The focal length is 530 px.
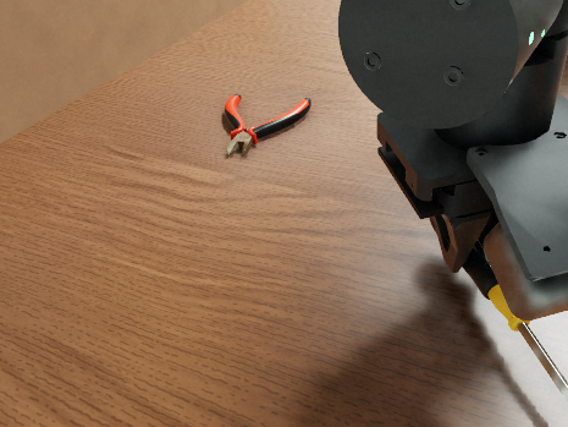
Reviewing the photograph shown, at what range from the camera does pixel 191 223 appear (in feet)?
1.34

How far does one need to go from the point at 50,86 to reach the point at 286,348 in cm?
41.6

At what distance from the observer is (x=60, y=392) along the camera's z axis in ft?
1.00

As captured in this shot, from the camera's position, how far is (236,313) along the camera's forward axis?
1.096ft

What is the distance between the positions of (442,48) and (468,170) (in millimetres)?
98

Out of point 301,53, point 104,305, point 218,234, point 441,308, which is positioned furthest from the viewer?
point 301,53

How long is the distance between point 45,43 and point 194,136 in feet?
0.62

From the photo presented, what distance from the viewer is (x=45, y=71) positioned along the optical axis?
22.07 inches

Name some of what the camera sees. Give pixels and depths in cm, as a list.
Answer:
- red handled pliers (242, 142): 48.2 cm

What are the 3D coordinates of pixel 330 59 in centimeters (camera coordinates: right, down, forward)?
(5.7, -18.8, 63.5)

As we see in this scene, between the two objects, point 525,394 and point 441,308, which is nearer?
point 525,394

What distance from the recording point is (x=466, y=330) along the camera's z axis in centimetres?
30.5

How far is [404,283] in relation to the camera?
33.9 cm

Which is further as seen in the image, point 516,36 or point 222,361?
point 222,361

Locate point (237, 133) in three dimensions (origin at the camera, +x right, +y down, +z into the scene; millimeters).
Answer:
(-43, -74, 493)

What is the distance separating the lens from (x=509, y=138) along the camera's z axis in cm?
23.4

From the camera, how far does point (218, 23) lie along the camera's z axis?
768 millimetres

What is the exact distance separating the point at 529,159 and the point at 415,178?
0.05 m
